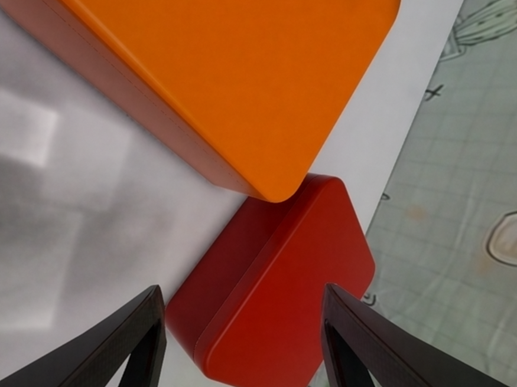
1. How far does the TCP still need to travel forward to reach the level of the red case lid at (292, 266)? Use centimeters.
Only counting the approach direction, the red case lid at (292, 266) is forward of the fingertip plane by 9.3 centimeters.
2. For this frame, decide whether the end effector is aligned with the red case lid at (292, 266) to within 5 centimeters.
No
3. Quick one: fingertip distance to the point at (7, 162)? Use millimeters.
The point at (7, 162) is located 136 millimeters from the end effector's fingertips.
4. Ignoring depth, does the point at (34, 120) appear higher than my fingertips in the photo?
Yes.
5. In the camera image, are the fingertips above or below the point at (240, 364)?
The fingertips appear above the point at (240, 364) in the camera image.
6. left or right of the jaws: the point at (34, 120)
To grasp the point at (34, 120), the jaws have to slide left.
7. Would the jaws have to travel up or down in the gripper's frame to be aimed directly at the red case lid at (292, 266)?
To aim directly at the red case lid at (292, 266), the end effector must shift, in its own frame, down.
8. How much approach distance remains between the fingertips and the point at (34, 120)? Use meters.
Ignoring sideways offset, the point at (34, 120) is ahead of the fingertips along the gripper's pointing direction by 0.072 meters.
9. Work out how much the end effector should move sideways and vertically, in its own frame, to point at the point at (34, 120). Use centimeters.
The in-plane displacement from the gripper axis to the point at (34, 120) amounts to 10.6 centimeters left and 5.1 centimeters up.
